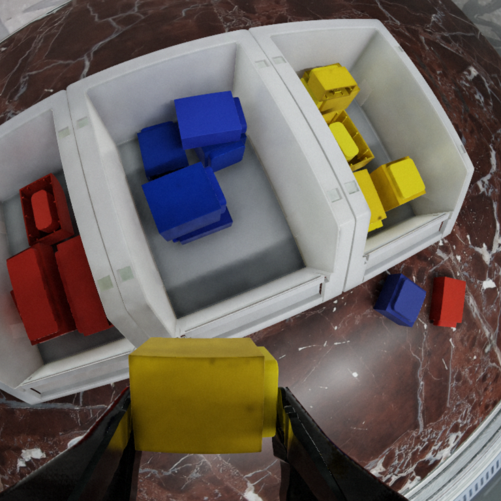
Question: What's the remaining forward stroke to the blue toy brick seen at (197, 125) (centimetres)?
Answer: About 13 centimetres.

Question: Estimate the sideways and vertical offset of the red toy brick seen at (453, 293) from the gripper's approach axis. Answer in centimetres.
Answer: The sideways and vertical offset from the gripper's axis to the red toy brick seen at (453, 293) is 21 centimetres right and 3 centimetres down.

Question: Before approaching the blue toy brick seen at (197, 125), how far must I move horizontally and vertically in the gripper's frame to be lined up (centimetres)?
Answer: The gripper should go 1 centimetre to the left and 9 centimetres up.

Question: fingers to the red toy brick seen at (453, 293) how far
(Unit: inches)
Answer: It's 9 inches.

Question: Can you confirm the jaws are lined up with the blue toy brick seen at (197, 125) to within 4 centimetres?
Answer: no

